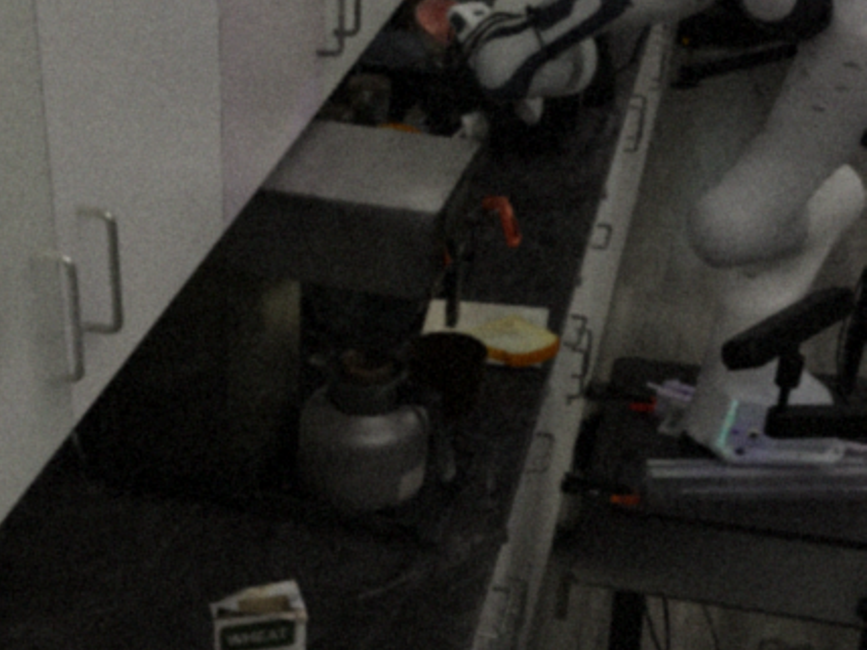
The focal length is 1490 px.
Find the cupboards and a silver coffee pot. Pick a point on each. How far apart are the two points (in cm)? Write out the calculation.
Cupboards: pixel (282, 69), depth ~ 164.3 cm
Silver coffee pot: pixel (389, 428), depth ~ 183.4 cm
Difference in the image plane ~ 41.4 cm
Depth difference = 183.4 - 164.3 = 19.1 cm
Straight-line distance = sqrt(difference in the image plane**2 + depth difference**2) = sqrt(41.4**2 + 19.1**2) = 45.6 cm
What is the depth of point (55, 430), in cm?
118.6
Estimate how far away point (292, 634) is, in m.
1.49
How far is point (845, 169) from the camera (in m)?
1.94
